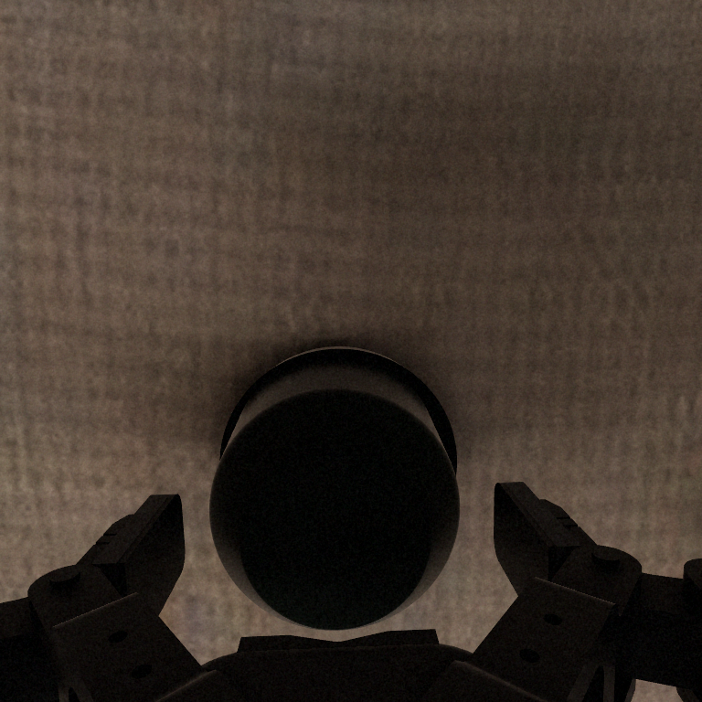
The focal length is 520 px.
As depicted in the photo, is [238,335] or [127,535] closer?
[127,535]

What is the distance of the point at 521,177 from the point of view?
0.187 meters

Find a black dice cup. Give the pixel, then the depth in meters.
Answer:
(322, 506), 0.128 meters

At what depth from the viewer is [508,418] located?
0.199 meters

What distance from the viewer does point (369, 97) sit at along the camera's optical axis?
18.2 centimetres

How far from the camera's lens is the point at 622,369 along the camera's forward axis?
0.198 meters

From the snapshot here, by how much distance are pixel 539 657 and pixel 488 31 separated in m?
0.188

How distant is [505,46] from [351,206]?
76 mm

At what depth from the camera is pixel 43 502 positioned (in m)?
0.199

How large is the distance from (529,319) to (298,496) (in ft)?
0.373

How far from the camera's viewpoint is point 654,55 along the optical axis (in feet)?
0.599

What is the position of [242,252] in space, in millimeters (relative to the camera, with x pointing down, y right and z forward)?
(-35, -39, 188)

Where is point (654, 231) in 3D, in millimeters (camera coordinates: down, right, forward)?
(-44, 111, 191)

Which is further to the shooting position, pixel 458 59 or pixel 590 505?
pixel 590 505

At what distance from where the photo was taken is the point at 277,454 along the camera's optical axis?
5.14 inches

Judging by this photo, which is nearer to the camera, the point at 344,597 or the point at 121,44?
the point at 344,597

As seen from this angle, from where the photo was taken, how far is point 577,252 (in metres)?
0.191

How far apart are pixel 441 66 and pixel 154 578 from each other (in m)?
0.179
